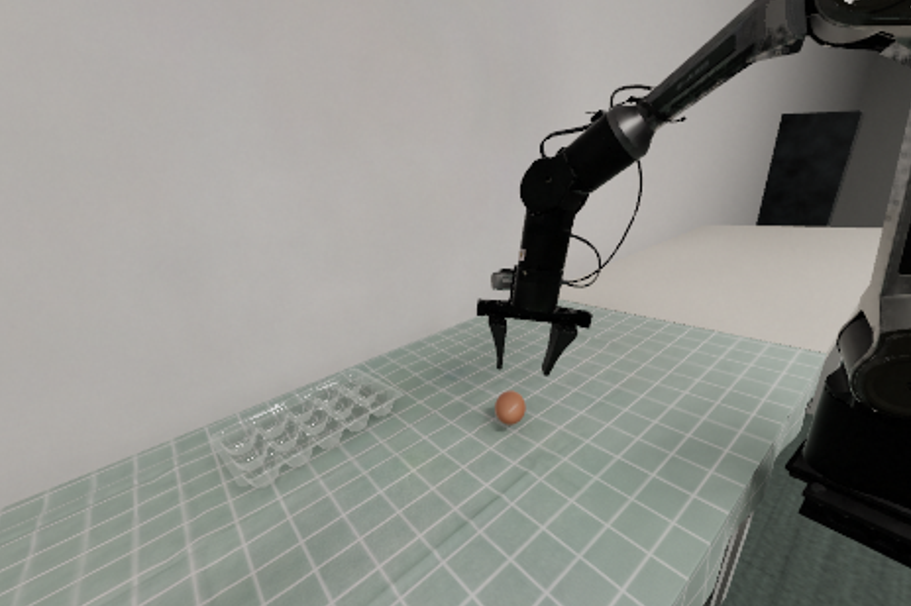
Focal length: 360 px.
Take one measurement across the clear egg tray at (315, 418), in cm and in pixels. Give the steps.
Physical size ≈ 24.1 cm
Edges: (227, 466), (388, 385)
Apparent size = √((388 - 227)² + (466 - 385)²) = 180 px
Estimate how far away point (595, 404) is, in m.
0.530
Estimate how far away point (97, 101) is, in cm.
43.2
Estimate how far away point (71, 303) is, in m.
0.463
